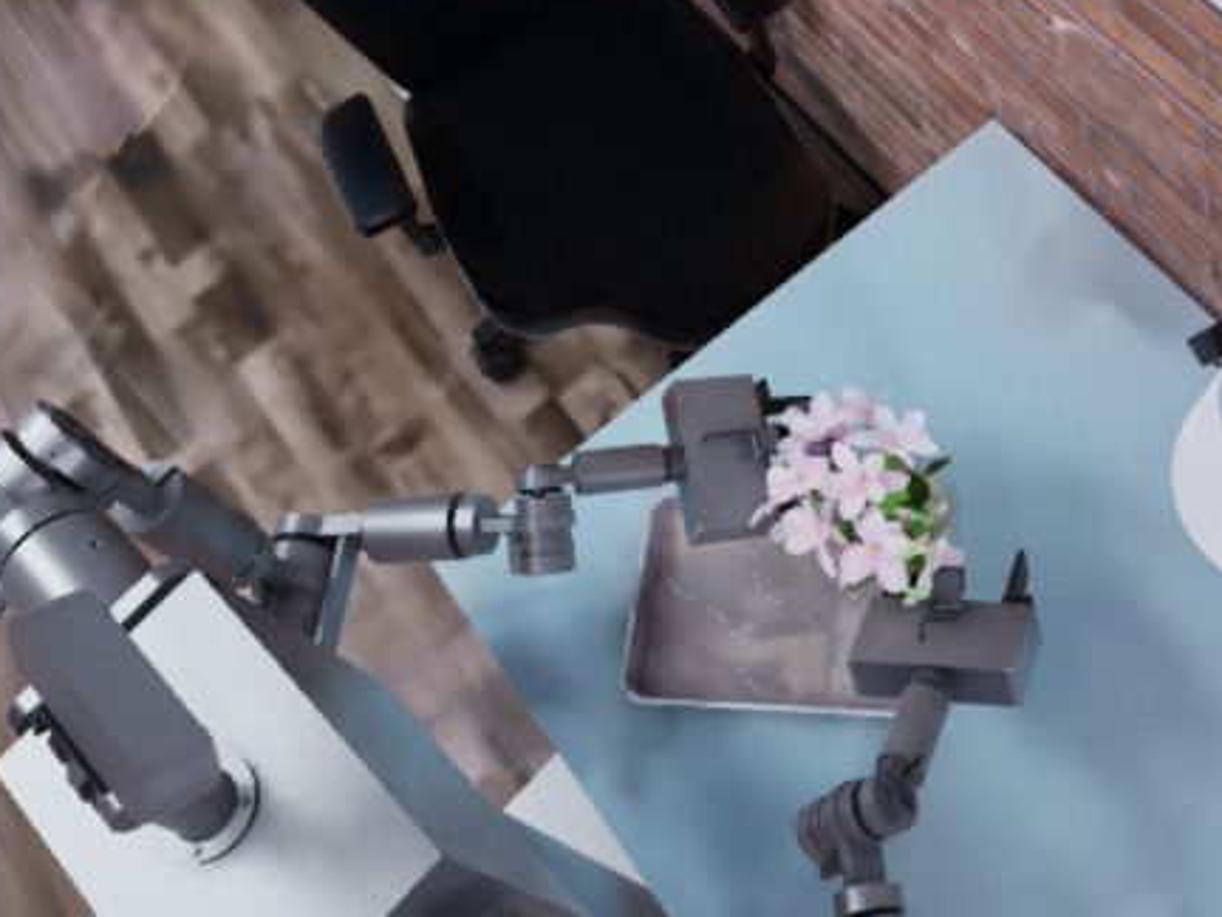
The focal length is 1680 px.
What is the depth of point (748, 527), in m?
1.577
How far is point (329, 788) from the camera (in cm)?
105.3
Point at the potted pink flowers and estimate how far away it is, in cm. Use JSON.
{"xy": [892, 530], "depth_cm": 148.3}
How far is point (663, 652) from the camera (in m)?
1.706
